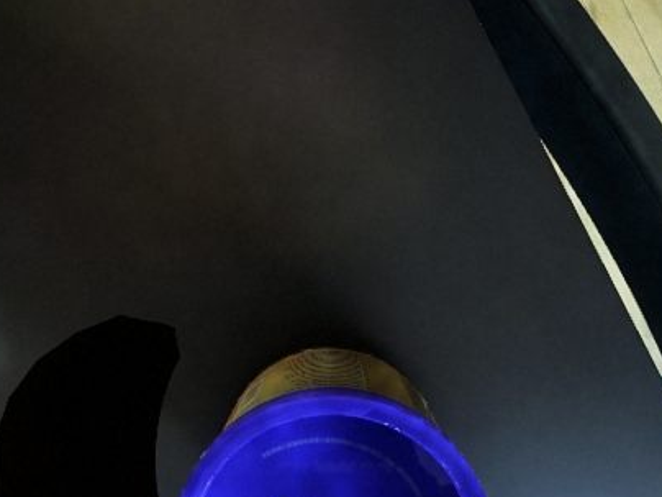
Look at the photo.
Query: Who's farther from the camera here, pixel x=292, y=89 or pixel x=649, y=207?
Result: pixel x=649, y=207
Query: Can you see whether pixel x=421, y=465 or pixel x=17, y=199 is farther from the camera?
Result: pixel x=17, y=199
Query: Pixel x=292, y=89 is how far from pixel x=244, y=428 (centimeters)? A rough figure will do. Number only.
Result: 12
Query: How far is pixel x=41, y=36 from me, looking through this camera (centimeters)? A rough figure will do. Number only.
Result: 19
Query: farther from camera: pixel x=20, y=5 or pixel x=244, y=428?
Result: pixel x=20, y=5
